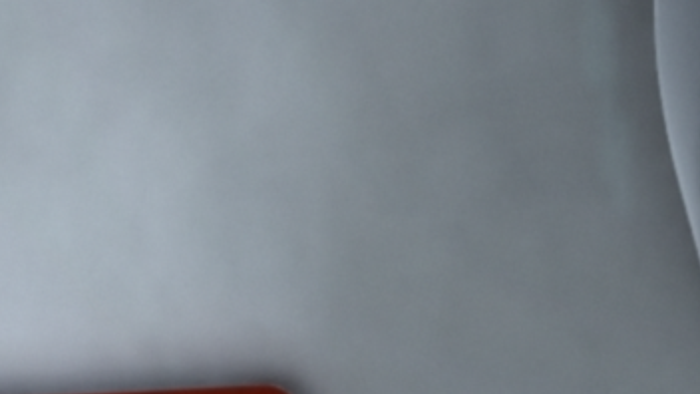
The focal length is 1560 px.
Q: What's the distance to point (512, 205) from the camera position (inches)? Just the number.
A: 12.6
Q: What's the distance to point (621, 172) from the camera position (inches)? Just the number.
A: 12.5
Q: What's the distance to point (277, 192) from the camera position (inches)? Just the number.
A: 12.7
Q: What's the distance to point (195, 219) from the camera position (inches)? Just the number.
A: 12.9
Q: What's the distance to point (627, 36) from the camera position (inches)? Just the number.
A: 12.0
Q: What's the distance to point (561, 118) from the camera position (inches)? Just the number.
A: 12.3
